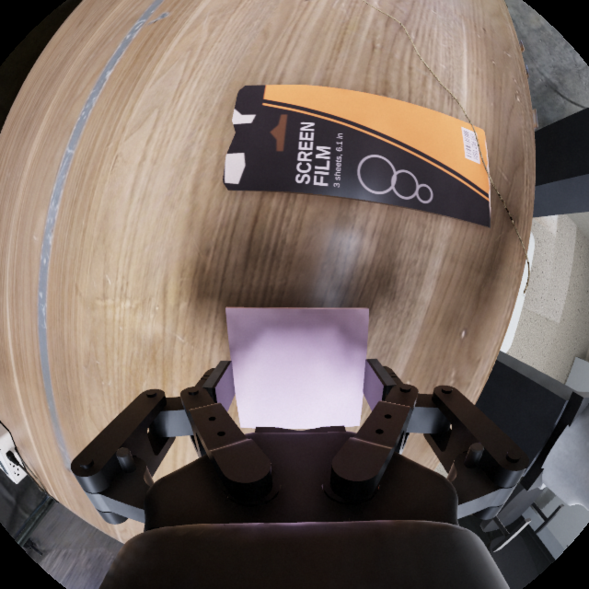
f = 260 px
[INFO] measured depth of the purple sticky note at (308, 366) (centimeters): 14.0
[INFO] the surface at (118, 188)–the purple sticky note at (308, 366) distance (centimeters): 20.2
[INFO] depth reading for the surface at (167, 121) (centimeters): 15.7
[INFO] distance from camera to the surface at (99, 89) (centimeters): 14.8
